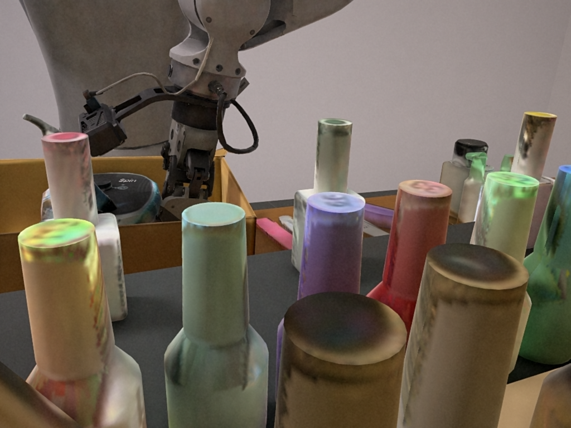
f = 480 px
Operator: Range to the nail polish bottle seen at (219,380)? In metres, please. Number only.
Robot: 0.127
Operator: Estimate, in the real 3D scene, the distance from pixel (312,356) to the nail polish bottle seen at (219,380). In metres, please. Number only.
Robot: 0.078
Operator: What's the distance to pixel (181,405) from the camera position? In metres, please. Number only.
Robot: 0.131
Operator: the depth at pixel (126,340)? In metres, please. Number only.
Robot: 0.191
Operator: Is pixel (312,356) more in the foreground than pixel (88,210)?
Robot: yes
